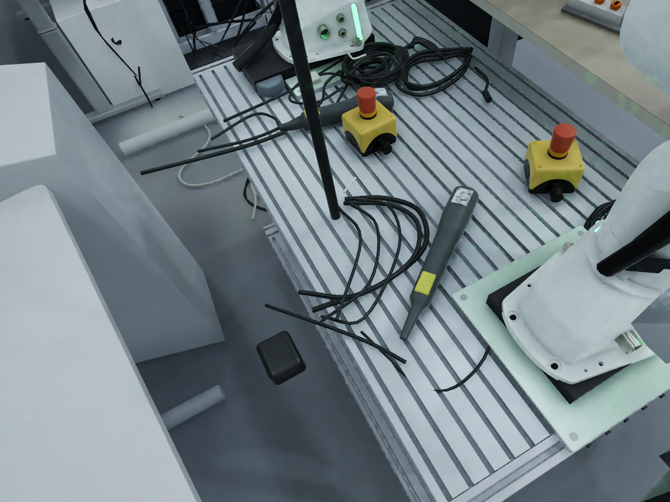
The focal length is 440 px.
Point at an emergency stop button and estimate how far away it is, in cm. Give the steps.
Pixel: (373, 130)
Edge pixels: (355, 107), (389, 153)
Size in the image = sqrt((389 - 355)^2 + (153 - 107)^2) = 57 px
Actual size: about 10.5 cm
Depth = focal length * actual size / size in the image = 440 * 10.5 / 57 = 81.1 cm
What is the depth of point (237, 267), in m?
1.615
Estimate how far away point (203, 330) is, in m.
1.366
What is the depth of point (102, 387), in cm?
58.6
